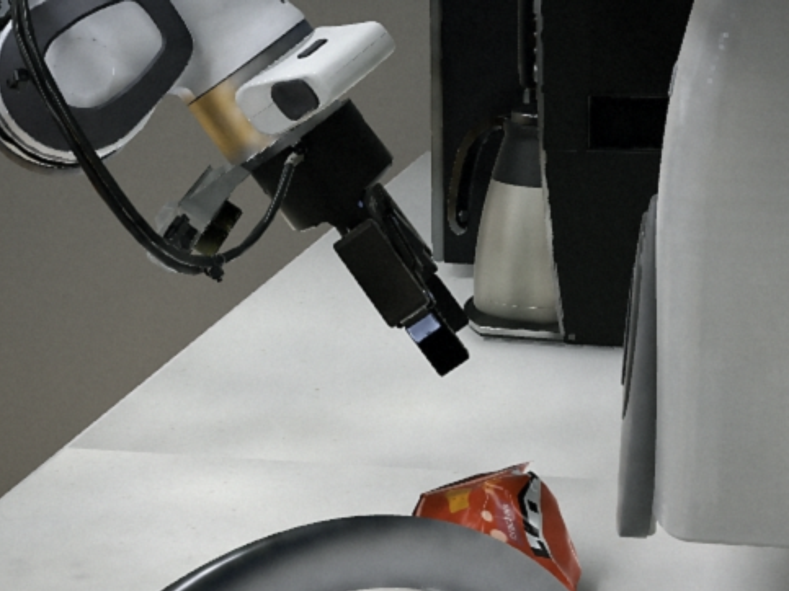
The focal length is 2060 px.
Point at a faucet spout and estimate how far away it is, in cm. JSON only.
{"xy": [368, 552], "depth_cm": 48.2}
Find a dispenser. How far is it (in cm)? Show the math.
Pixel: (636, 368)
Opposite edges: (636, 538), (637, 243)
Size in the image = sqrt((637 - 636)**2 + (538 - 243)**2) = 295 px
Physical size ~ 12.3 cm
Distance = focal length * physical size / size in the image = 2060 * 12.3 / 295 = 85.9 cm
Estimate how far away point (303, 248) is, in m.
3.10
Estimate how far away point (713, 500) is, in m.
0.82
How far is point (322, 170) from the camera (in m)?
1.20
